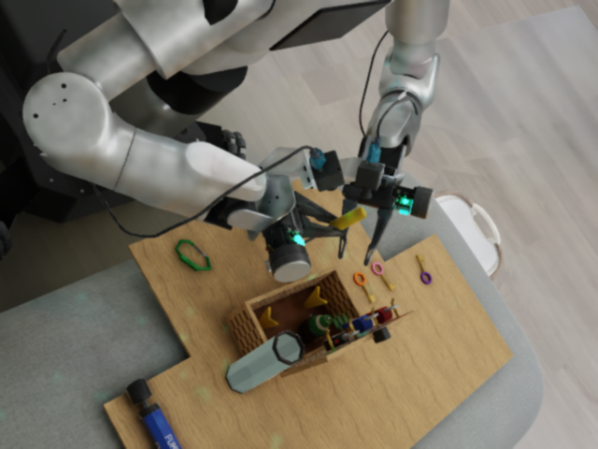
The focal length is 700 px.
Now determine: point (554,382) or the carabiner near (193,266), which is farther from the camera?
point (554,382)
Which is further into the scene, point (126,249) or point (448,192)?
point (448,192)
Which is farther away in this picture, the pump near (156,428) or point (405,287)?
point (405,287)
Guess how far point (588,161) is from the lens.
2.44 meters
